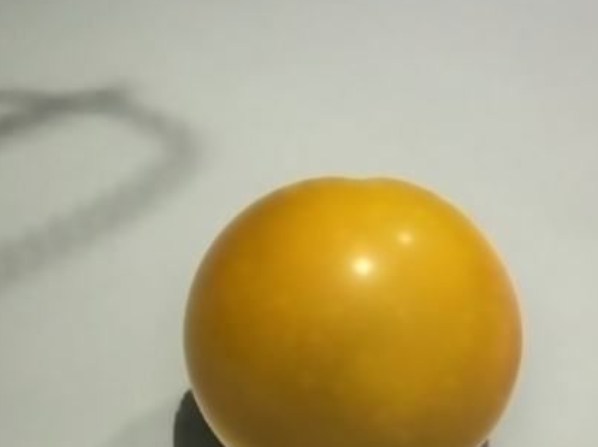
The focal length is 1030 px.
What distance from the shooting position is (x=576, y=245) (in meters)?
0.262

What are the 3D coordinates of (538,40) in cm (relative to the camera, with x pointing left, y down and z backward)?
(-8.4, -6.4, -35.9)

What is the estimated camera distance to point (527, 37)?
36.1 cm

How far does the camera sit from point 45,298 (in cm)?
24.5

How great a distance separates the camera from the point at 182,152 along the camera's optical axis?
298 mm

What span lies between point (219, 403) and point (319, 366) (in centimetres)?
2.2

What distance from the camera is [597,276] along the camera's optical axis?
9.90 inches

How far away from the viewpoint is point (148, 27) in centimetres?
36.5

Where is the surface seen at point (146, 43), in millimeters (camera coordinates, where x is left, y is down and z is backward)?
(51, -61, -355)

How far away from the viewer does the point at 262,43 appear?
1.167 ft

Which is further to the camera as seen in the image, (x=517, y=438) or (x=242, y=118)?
(x=242, y=118)

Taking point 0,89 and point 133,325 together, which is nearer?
point 133,325

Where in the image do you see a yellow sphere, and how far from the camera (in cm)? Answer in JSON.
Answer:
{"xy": [291, 354], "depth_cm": 16.4}

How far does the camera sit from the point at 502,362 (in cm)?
17.5

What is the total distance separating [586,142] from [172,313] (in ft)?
0.455

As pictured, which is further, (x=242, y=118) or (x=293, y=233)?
(x=242, y=118)

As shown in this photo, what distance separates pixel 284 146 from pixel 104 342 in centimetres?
9.3

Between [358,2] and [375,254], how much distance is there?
0.771ft
